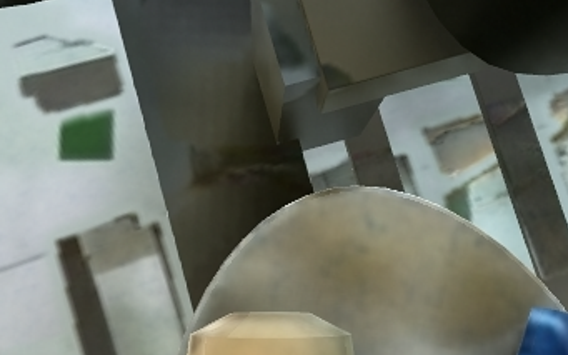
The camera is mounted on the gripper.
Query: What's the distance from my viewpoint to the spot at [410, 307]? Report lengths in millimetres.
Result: Roughly 112 mm.
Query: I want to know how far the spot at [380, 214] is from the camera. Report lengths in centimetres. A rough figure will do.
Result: Roughly 11 cm.
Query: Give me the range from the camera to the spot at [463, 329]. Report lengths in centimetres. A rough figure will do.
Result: Roughly 11 cm.
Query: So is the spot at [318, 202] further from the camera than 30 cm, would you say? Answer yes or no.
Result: No.
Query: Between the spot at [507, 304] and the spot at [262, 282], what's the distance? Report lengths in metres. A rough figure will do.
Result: Roughly 0.04 m.
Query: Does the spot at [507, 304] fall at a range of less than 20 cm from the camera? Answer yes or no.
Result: Yes.
